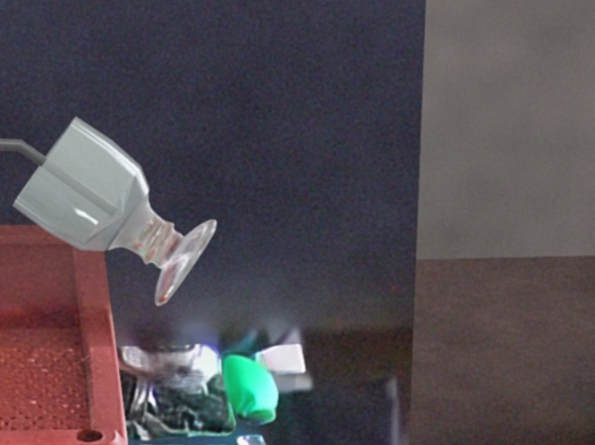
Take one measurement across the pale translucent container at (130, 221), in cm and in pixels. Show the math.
Physical size ≈ 12.3 cm
Edges: (44, 161), (193, 265)
Size in pixels = √((193 − 44)² + (265 − 161)²) = 182 px
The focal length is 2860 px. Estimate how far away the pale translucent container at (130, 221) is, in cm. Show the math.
Distance = focal length × physical size / size in pixels = 2860 × 12.3 / 182 = 193.3 cm
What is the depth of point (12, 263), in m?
2.60
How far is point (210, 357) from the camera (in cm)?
274.2
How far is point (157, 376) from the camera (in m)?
2.70
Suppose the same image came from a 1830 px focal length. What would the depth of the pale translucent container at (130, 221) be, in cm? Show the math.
Distance = focal length × physical size / size in pixels = 1830 × 12.3 / 182 = 123.7 cm
